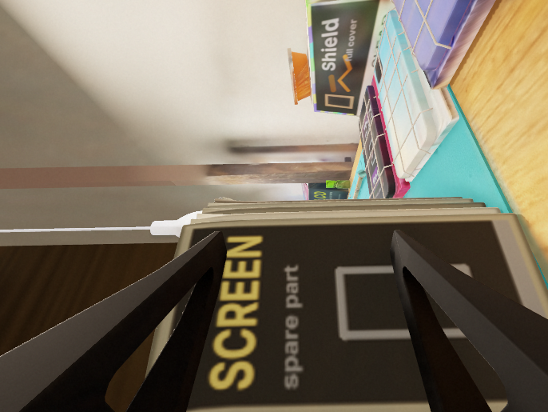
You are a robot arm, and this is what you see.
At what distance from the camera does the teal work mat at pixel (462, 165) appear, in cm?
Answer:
It's roughly 13.6cm from the lens.
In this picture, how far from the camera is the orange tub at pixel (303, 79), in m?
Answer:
Maybe 0.347m.
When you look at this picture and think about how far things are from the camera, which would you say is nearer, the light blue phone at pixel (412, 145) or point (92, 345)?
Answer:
The nearer one is point (92, 345).
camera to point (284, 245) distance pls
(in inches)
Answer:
Approximately 4.6in.
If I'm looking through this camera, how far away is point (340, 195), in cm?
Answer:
The camera is 61.7cm from point (340, 195).
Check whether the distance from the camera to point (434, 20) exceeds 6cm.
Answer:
Yes
